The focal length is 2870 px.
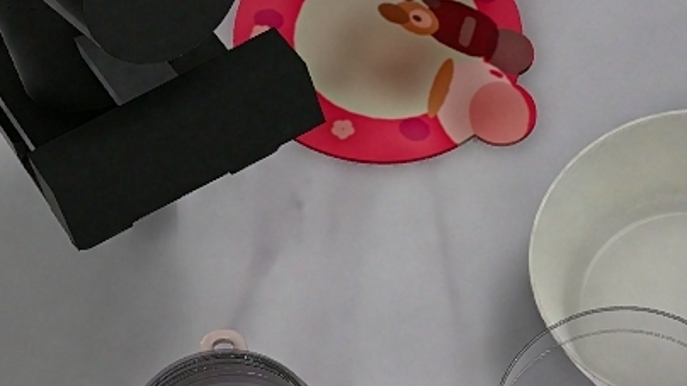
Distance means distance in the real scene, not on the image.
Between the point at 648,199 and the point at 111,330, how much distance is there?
0.21 m

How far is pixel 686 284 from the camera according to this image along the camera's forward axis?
3.517ft

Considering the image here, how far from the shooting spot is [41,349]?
3.530ft

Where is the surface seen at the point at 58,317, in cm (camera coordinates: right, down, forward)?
(-10.8, 4.7, 108.2)

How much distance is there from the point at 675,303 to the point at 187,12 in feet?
0.88

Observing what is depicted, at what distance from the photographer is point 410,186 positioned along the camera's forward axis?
3.609 feet

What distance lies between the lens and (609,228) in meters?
1.08

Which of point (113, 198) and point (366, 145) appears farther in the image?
point (366, 145)

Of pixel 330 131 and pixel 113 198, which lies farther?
pixel 330 131

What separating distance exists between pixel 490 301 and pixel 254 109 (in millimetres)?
197

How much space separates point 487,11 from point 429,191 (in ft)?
0.27

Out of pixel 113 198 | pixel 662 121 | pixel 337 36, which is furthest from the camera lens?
pixel 337 36

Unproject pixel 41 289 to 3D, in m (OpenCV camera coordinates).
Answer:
(-0.115, 0.037, 1.088)

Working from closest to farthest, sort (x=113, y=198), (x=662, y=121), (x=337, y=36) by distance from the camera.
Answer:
(x=113, y=198) → (x=662, y=121) → (x=337, y=36)

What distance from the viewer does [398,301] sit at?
3.535 feet

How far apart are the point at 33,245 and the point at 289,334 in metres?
0.11

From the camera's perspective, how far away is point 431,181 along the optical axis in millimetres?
1101

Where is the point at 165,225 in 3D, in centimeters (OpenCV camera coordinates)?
(-6.8, 1.2, 109.8)

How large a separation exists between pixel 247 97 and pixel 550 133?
0.23 meters

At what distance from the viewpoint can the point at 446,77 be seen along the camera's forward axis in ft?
3.67

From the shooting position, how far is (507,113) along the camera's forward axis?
1109mm

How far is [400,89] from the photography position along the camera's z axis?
1.12 m
